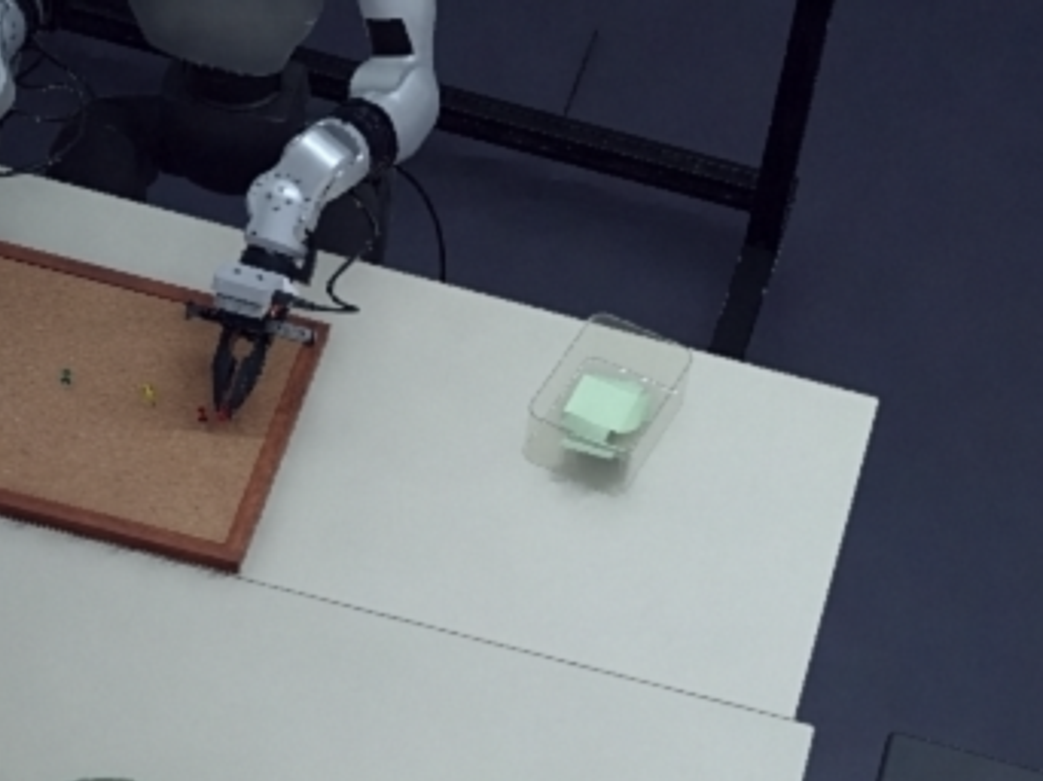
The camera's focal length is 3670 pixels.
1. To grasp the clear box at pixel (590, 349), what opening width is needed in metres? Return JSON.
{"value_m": 0.11}
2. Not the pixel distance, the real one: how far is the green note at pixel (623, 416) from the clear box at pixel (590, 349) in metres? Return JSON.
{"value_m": 0.08}
